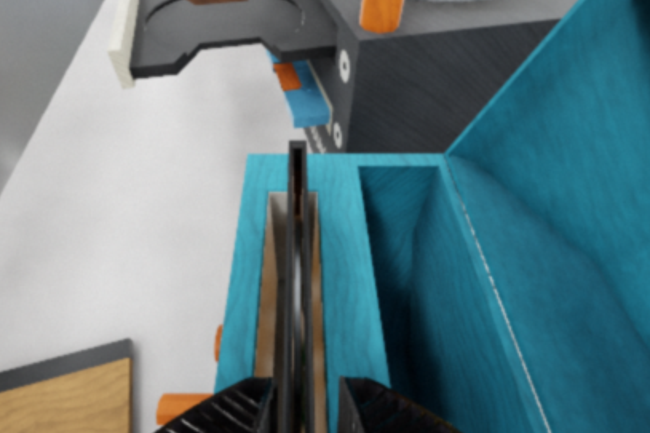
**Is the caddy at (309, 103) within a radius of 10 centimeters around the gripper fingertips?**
no

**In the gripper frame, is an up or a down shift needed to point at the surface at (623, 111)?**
It's up.

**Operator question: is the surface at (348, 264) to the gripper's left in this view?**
no

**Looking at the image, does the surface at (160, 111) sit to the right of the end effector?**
no

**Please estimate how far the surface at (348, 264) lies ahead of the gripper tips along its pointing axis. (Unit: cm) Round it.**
6 centimeters.

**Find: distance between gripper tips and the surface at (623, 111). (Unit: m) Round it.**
0.18 meters in a straight line.

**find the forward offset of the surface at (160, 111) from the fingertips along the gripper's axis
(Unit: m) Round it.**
Around 0.35 meters forward.

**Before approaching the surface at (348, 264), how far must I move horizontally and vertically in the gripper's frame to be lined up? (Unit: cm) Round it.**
It's 2 centimeters right and 3 centimeters up in the gripper's frame.

